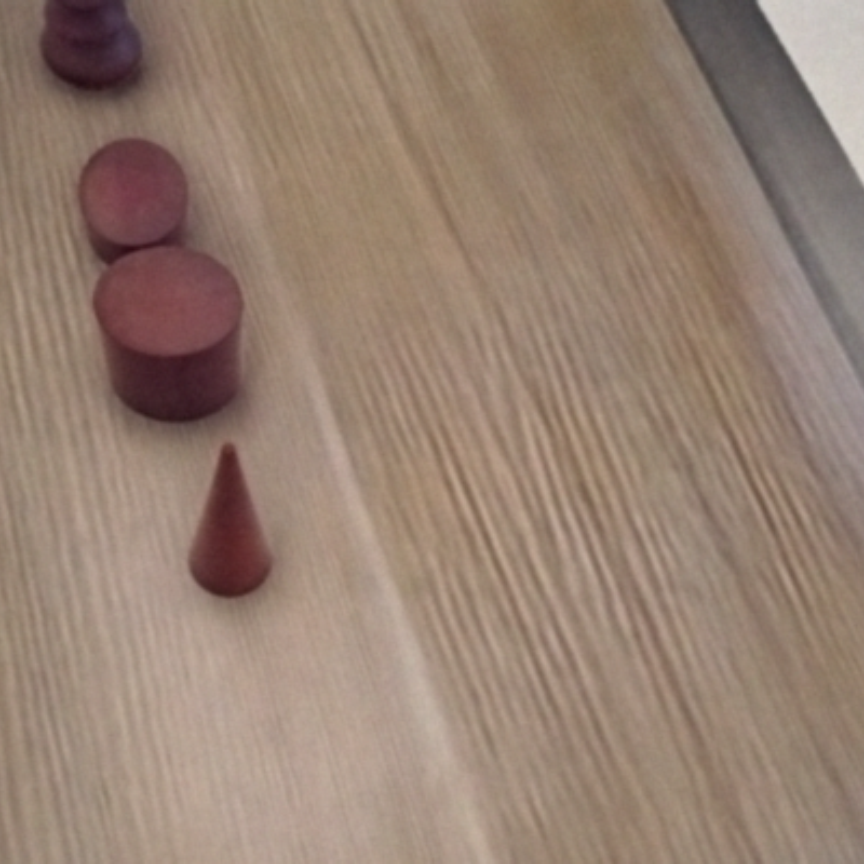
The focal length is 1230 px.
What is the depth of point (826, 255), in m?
0.429
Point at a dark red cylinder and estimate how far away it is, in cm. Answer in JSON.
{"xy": [178, 320], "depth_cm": 34.0}
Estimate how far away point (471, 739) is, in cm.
34.1
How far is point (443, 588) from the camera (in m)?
0.360
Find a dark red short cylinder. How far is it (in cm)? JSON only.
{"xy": [135, 197], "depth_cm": 38.4}
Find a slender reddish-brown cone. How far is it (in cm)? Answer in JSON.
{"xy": [230, 528], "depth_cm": 31.6}
